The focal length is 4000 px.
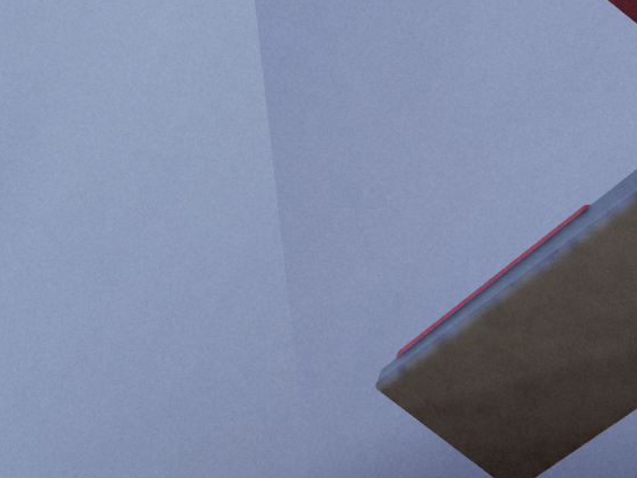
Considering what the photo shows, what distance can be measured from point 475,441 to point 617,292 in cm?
3.8

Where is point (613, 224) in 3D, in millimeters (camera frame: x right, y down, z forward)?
(37, -2, 499)

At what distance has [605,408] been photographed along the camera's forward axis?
1.714 ft

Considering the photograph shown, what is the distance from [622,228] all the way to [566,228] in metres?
0.011

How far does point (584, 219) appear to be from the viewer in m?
0.504

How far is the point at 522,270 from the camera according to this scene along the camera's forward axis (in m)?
0.512

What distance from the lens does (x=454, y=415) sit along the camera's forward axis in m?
0.532

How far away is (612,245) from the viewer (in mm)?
502

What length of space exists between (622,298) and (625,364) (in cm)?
1.2

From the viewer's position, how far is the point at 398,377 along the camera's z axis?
0.530 meters

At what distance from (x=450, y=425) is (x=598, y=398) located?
0.90 inches

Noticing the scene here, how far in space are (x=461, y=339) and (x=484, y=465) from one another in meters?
0.023

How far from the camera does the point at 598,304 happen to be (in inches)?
20.07

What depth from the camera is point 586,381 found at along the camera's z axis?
0.520 meters

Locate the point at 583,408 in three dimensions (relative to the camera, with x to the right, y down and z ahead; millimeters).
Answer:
(35, 22, 524)

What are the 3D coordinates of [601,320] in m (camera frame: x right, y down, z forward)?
(0.036, 0.010, 0.512)

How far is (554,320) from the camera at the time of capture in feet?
1.687
